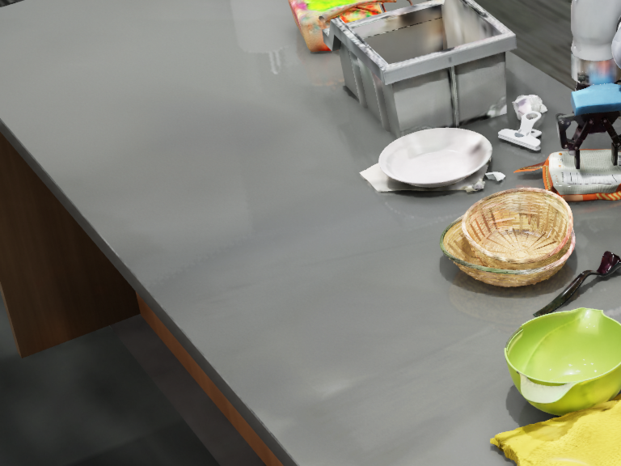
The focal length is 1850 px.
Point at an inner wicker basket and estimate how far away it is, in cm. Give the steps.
Pixel: (531, 254)
Edges: (461, 228), (572, 228)
Size in the image = 572 - 461 = 111 px
Physical size ≈ 18.8 cm
Distance = focal length · physical size / size in the image = 1850 · 18.8 / 111 = 313.3 cm
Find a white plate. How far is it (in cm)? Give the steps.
Pixel: (399, 158)
Edges: (379, 164), (492, 150)
Size in the image = √((492 - 379)² + (164 - 150)²) = 114 px
Physical size ≈ 20.8 cm
Distance = focal length · physical size / size in the image = 1850 · 20.8 / 114 = 337.5 cm
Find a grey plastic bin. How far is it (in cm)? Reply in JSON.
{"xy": [437, 86], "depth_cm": 348.6}
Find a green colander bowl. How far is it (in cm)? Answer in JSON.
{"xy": [561, 352], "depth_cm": 280.6}
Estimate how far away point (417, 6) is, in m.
3.77
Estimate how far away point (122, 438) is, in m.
4.38
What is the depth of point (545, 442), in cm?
263.5
